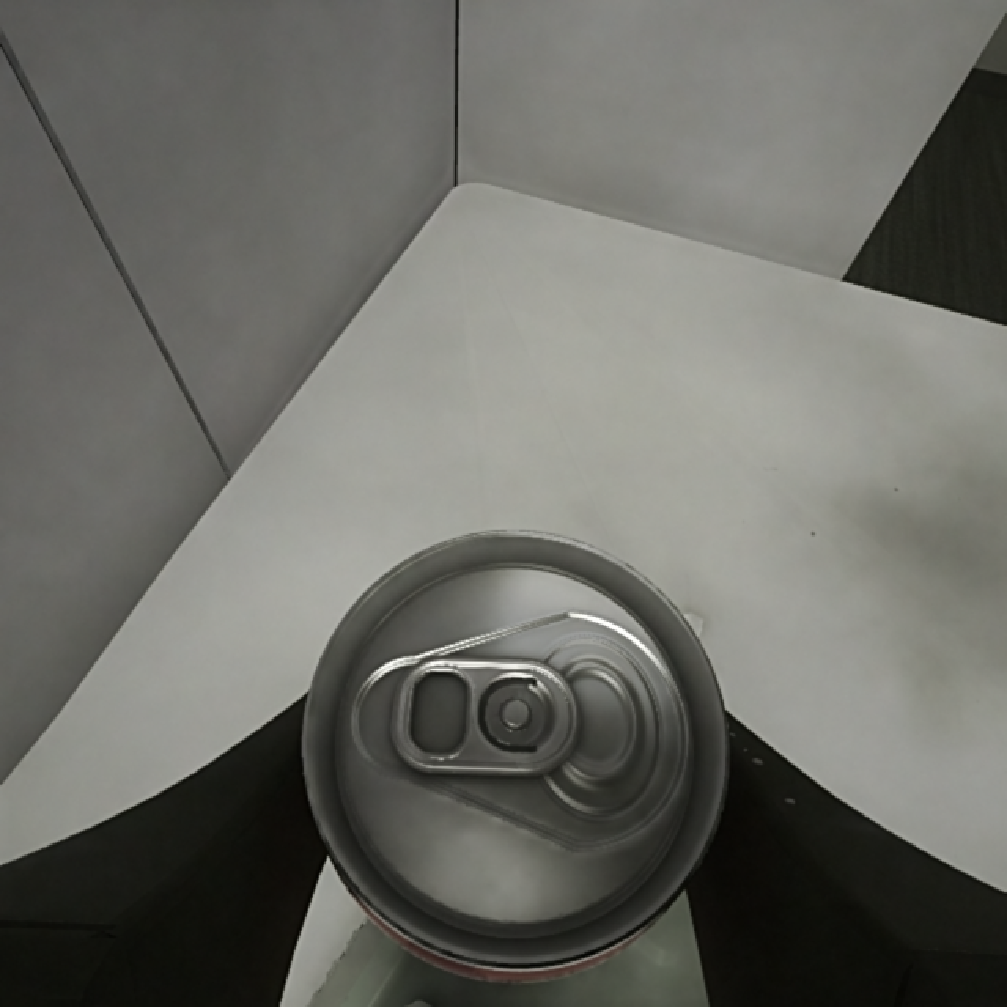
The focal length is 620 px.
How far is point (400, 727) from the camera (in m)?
0.08
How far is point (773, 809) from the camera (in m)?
0.08
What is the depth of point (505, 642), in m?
0.09
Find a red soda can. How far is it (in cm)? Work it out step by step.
Location: (463, 806)
Endpoints: (358, 598), (668, 908)
Size in the image = sqrt((668 - 358)^2 + (908 - 598)^2) = 438 px
True size ≈ 5.3 cm
Depth = focal length * true size / size in the image = 620 * 5.3 / 438 = 7.5 cm
